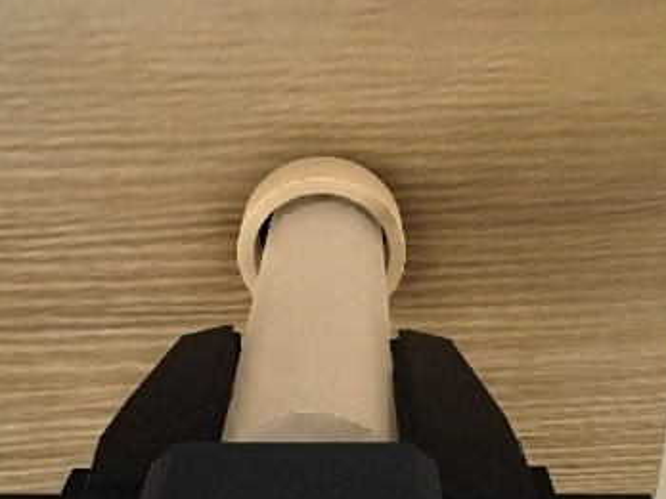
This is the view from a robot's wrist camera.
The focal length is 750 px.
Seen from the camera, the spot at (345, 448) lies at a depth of 75 mm.
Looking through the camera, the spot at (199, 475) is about 72 mm away.
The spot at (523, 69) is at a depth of 176 mm.
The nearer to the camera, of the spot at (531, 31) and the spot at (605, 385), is the spot at (531, 31).
